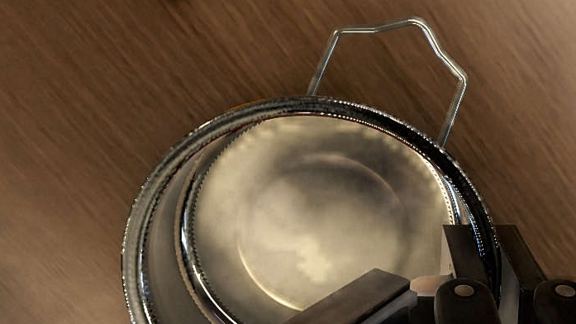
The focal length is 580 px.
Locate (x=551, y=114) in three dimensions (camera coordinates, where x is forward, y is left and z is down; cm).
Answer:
(18.7, -8.9, -1.6)

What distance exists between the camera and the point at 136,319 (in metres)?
0.163

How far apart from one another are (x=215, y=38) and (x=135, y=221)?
70mm

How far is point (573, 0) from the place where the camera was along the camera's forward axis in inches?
6.93

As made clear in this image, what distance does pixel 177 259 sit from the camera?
185mm

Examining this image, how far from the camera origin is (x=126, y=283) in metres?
0.160

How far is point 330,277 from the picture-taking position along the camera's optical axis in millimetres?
185

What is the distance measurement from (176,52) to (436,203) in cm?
9.8

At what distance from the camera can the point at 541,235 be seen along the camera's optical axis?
0.200 meters

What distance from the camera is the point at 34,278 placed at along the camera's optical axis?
0.230 metres

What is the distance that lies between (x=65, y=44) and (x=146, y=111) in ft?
0.108

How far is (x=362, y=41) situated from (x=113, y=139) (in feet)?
0.300

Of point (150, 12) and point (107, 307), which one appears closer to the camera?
point (150, 12)

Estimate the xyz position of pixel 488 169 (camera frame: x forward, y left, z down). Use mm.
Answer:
(196, -70, 2)

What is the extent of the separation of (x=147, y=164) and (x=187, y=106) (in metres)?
0.026

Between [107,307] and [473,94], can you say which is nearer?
[473,94]

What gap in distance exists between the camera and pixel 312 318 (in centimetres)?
10.6

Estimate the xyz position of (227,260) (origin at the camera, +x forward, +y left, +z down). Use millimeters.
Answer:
(189, 18, 31)

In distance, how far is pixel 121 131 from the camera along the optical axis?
0.209 m

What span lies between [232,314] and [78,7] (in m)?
0.111
